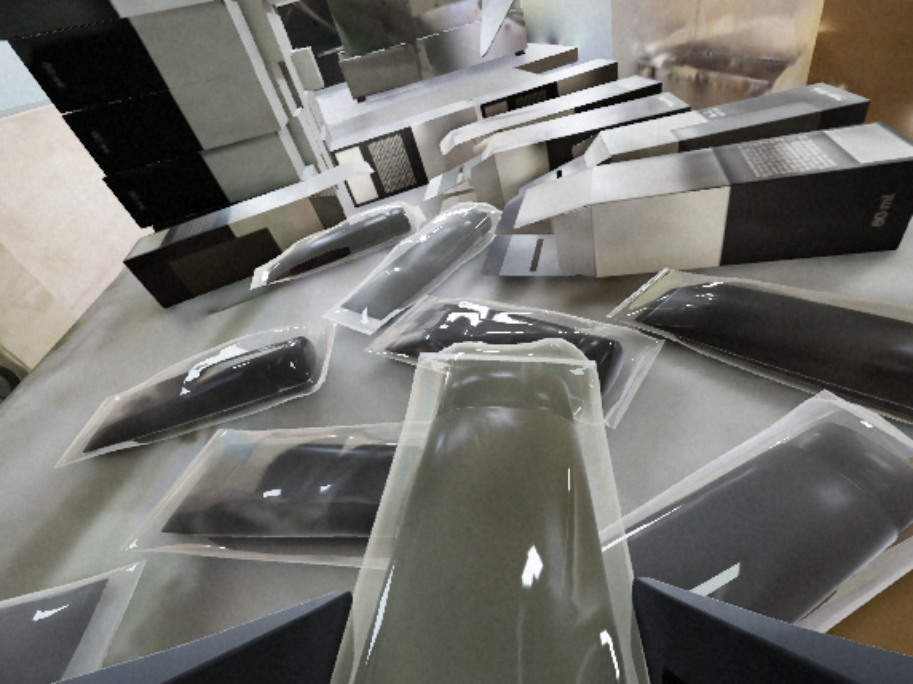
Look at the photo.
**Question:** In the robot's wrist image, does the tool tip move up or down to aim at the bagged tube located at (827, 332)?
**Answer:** up

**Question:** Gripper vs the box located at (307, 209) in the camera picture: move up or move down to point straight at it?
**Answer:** up

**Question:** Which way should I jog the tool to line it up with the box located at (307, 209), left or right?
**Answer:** left

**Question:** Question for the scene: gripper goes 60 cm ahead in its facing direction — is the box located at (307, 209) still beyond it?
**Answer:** no

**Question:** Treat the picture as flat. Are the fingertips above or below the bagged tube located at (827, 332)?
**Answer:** below

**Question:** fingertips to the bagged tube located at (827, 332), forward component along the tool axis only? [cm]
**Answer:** roughly 10.2 cm

